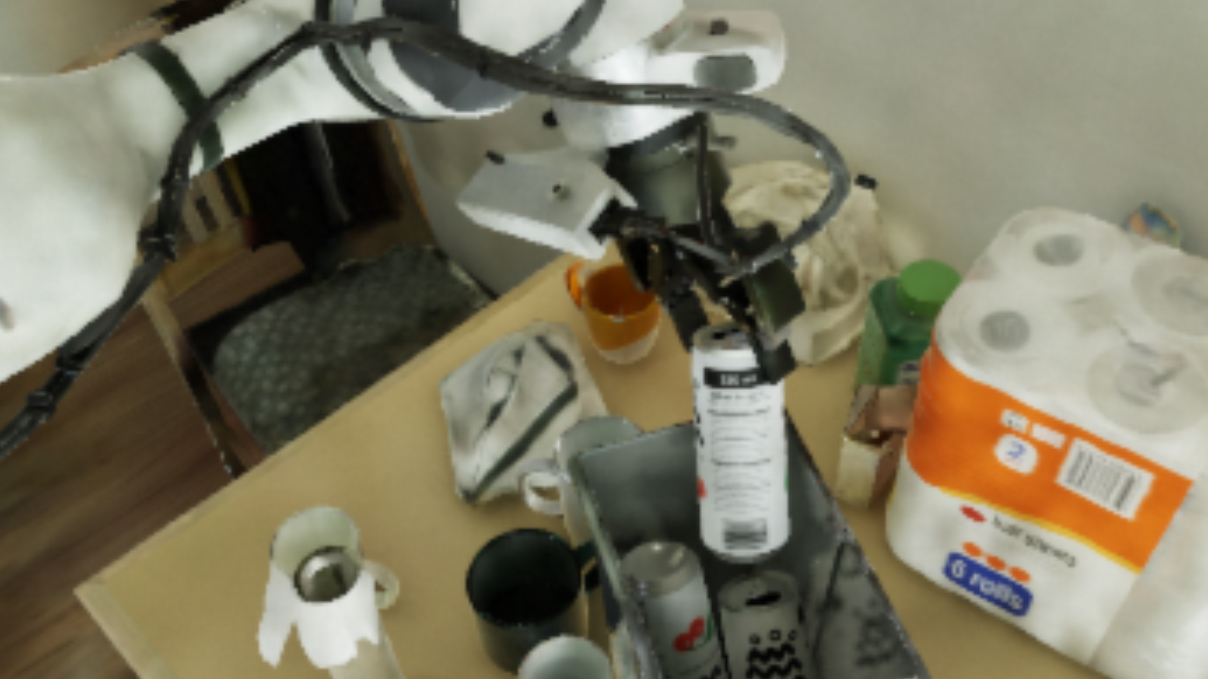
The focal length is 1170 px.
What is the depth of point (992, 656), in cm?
104.2
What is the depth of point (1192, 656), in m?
0.947
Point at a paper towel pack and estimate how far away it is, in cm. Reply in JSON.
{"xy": [1146, 519], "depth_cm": 87.3}
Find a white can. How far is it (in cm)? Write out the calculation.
Location: (730, 477)
Edges: (697, 444), (784, 440)
Span in the image = √((784 - 697)² + (444 - 440)²) = 87 px
Real span ≈ 5.4 cm
Distance from the camera = focal length × real span / span in the image = 1170 × 5.4 / 87 = 72.6 cm
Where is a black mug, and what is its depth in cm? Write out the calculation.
Location: (505, 596)
Edges: (469, 602), (587, 602)
Span in the image = 587 - 469 = 118 px
Real span ≈ 10.9 cm
Distance from the camera = focal length × real span / span in the image = 1170 × 10.9 / 118 = 108.1 cm
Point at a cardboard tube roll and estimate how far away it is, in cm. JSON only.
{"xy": [358, 638], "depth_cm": 79.1}
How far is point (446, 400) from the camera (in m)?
1.227
